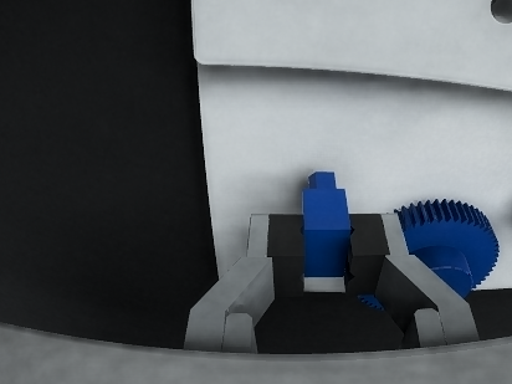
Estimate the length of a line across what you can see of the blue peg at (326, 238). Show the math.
Real span ≈ 3.2 cm
Edge pixels: (326, 171), (326, 276)
Span in the image = 276 - 171 = 105 px
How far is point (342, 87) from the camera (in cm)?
11.1
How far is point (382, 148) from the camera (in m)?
0.124
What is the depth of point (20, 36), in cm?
10.4
